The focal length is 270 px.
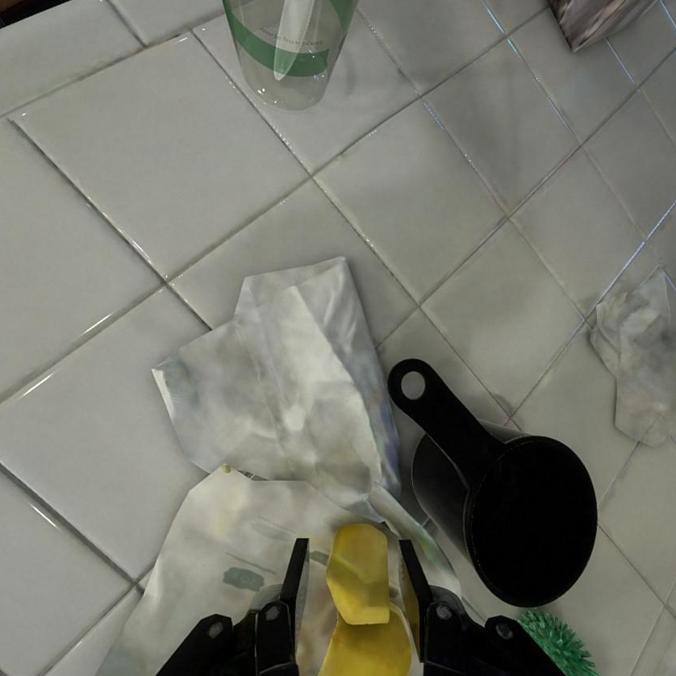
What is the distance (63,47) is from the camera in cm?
14.3

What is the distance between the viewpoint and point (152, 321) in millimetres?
151

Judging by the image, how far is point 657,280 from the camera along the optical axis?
204 millimetres

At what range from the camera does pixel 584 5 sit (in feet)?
0.674

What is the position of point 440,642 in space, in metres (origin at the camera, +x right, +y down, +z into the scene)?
(0.034, 0.098, 0.092)

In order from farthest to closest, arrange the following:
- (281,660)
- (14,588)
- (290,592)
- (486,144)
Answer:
(486,144)
(14,588)
(290,592)
(281,660)

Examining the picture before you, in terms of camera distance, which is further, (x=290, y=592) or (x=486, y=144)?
(x=486, y=144)

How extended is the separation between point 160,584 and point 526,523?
202mm

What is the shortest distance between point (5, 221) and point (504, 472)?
323 millimetres

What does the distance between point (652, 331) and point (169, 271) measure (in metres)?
0.370

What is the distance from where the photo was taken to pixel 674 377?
0.223 m

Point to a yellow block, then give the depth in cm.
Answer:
[349,580], 13.2 cm

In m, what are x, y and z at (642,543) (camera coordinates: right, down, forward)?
(0.256, 0.169, 0.226)

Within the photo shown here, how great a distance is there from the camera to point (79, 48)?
0.476 feet

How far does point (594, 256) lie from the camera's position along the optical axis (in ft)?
0.738

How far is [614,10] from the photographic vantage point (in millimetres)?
195

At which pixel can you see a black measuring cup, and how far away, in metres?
(544, 543), 0.150 metres

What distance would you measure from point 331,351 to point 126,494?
0.129m

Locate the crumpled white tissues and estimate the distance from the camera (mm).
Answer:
[623,332], 222 mm

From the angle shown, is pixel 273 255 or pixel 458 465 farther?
pixel 273 255
